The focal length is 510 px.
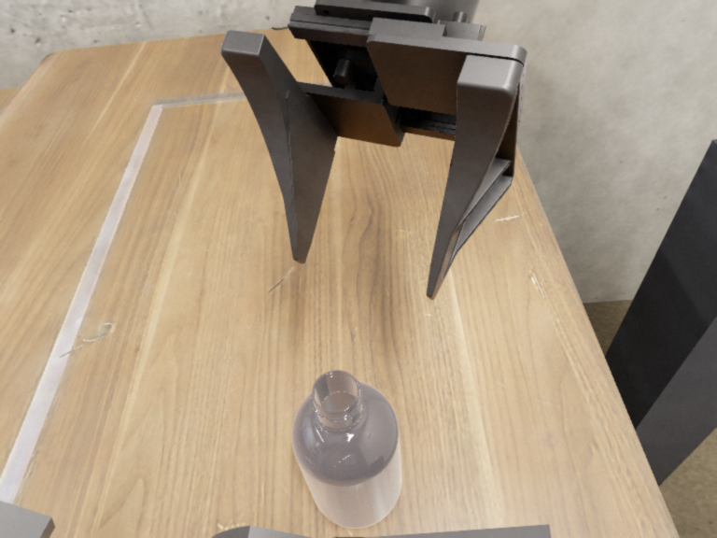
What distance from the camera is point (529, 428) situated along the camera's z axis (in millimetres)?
384

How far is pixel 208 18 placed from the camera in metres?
0.902

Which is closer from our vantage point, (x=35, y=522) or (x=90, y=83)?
(x=35, y=522)

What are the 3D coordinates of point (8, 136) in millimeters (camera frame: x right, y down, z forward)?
(-501, -189, 735)

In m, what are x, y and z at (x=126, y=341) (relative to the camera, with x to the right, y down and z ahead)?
(-0.213, 0.066, 0.471)

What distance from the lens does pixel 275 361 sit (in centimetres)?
44.2

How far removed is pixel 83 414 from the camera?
424 millimetres

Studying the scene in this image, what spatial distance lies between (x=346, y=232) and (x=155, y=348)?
0.719 feet

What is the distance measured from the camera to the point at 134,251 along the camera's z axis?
551mm

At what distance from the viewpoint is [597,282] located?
4.799 feet

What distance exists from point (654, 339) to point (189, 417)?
26.66 inches

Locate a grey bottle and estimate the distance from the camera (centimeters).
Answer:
(361,455), 27.0 centimeters

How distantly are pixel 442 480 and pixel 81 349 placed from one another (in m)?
0.338

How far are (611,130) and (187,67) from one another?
857 mm

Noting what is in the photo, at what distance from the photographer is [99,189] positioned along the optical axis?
0.632 m

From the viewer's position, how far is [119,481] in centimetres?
38.3

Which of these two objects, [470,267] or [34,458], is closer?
[34,458]

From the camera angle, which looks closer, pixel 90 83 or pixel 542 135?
pixel 90 83
